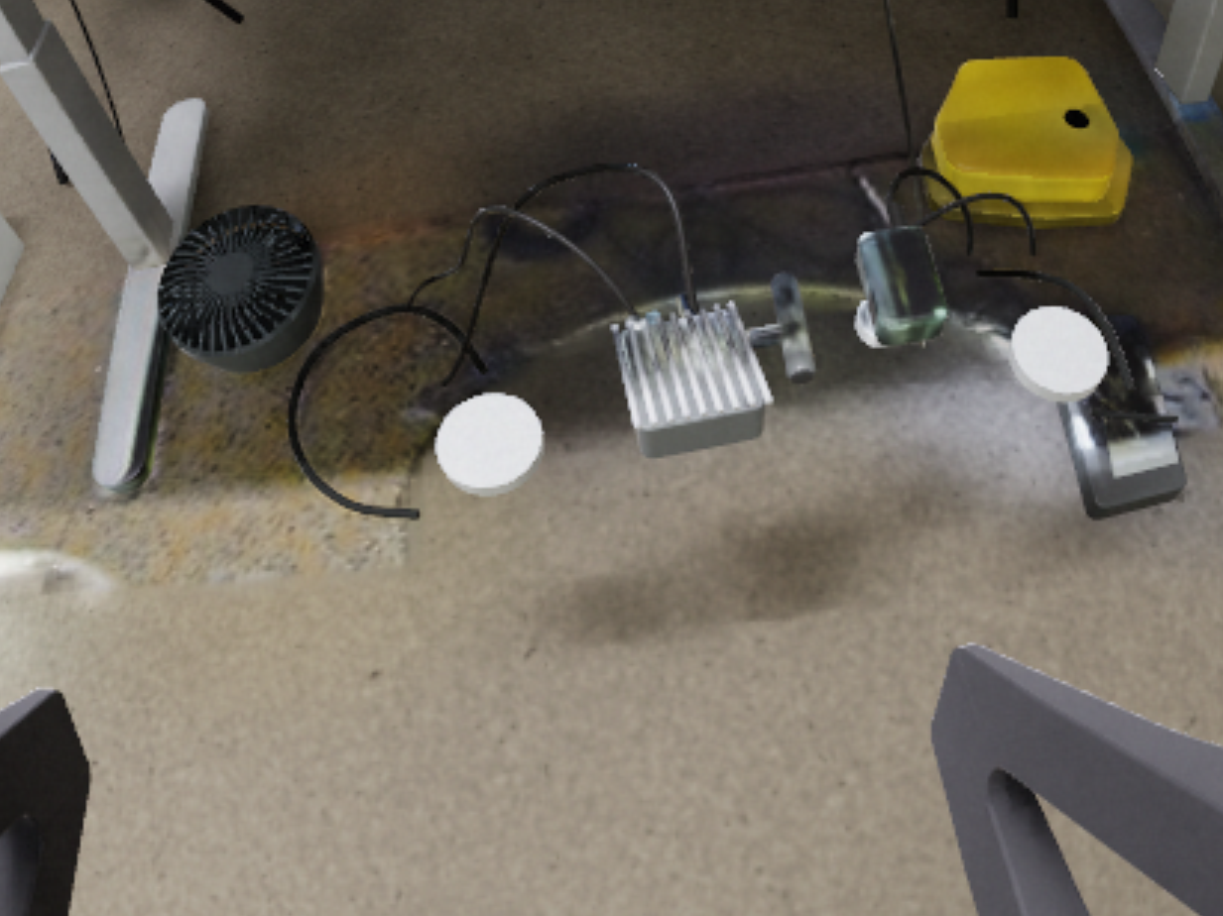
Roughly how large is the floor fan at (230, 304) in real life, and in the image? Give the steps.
True size ≈ 20.0 cm
Edges: (184, 350), (306, 229)
Size in pixels = √((306 - 184)² + (350 - 229)²) = 172 px
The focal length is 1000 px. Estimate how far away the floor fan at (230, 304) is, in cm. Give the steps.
Depth = focal length · true size / size in pixels = 1000 · 20.0 / 172 = 116.3 cm
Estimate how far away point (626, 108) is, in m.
1.285
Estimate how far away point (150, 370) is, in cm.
115.1
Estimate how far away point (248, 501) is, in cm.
104.9
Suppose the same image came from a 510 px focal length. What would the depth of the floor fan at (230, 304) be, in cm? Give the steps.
Depth = focal length · true size / size in pixels = 510 · 20.0 / 172 = 59.3 cm
